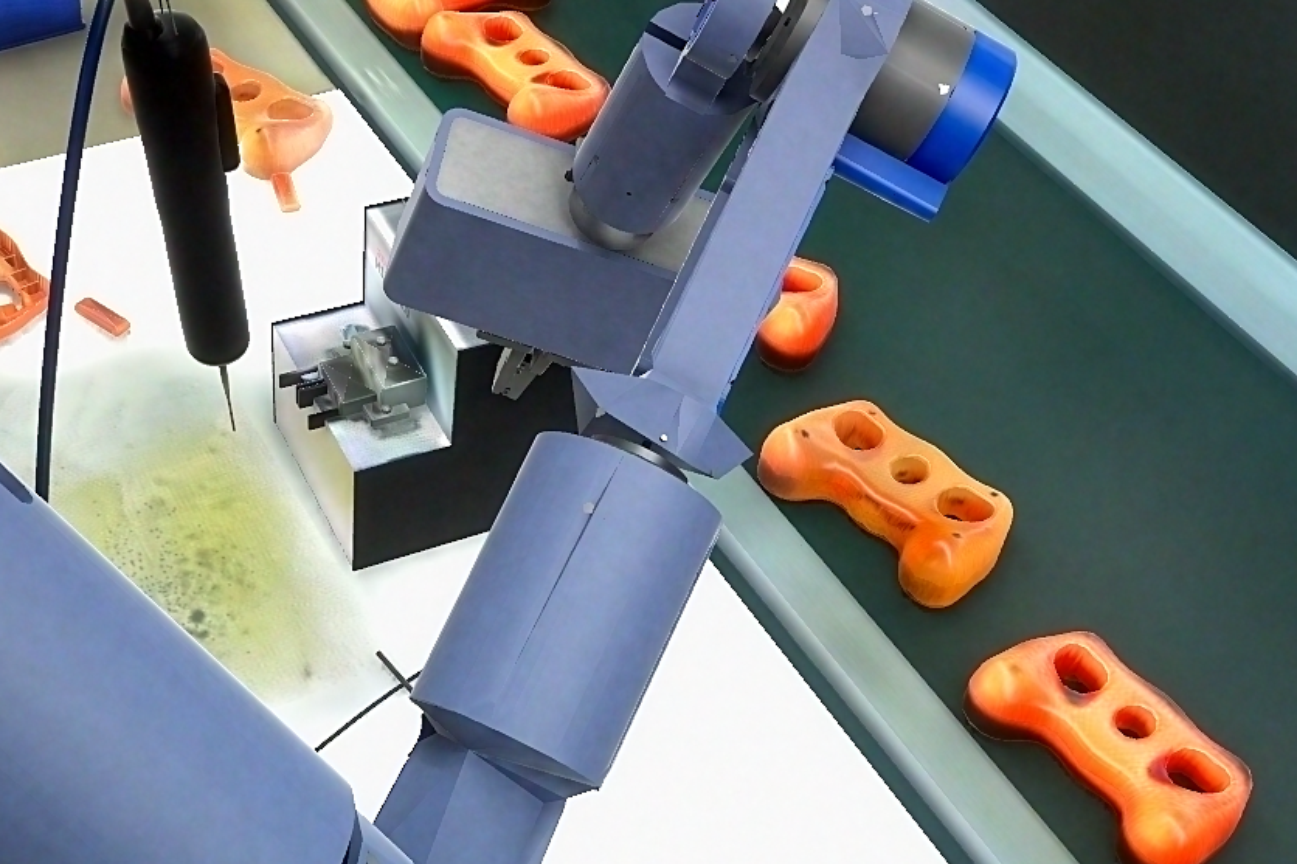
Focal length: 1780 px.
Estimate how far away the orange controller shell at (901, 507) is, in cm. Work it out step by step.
Actual span: about 14.0 cm
Edges: (783, 425), (991, 569)
Span in pixels = sqrt((991 - 783)^2 + (569 - 425)^2) = 253 px
Depth = focal length * actual span / span in pixels = 1780 * 14.0 / 253 = 98.5 cm
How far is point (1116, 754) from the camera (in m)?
0.89
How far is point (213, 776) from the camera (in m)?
0.39
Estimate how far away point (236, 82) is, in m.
1.24
